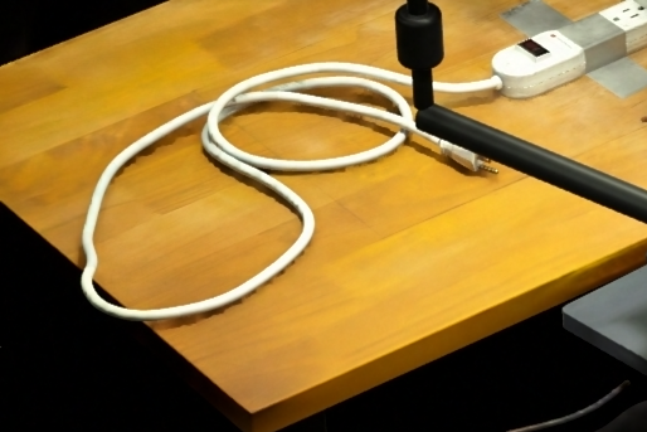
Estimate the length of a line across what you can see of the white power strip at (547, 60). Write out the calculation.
True size ≈ 8.5 cm
Endpoints: (497, 82), (580, 46)
Apparent size = sqrt((580 - 497)^2 + (82 - 46)^2) = 90 px
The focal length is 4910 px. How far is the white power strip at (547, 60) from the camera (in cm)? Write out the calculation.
Depth = focal length * true size / apparent size = 4910 * 8.5 / 90 = 463.7 cm
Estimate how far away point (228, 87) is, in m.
4.46
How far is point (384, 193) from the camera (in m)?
4.31
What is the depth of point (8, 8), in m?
4.52
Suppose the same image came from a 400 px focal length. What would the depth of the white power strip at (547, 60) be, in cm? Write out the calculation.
Depth = focal length * true size / apparent size = 400 * 8.5 / 90 = 37.8 cm
